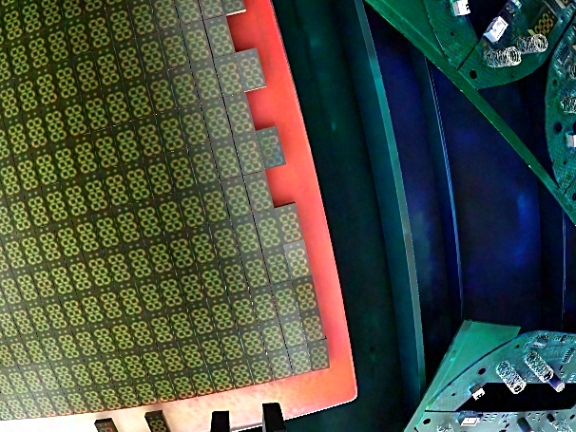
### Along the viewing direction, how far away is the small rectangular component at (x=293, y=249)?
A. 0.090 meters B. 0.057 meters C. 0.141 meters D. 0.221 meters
D

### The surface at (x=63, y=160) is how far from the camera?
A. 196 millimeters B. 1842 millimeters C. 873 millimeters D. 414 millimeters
A

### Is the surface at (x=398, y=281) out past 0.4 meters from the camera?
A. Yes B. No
B

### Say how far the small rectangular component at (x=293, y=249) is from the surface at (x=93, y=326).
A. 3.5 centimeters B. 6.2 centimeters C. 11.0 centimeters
C

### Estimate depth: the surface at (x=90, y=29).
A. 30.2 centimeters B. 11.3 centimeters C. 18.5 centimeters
C

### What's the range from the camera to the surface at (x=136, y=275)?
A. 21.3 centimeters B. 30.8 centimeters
A

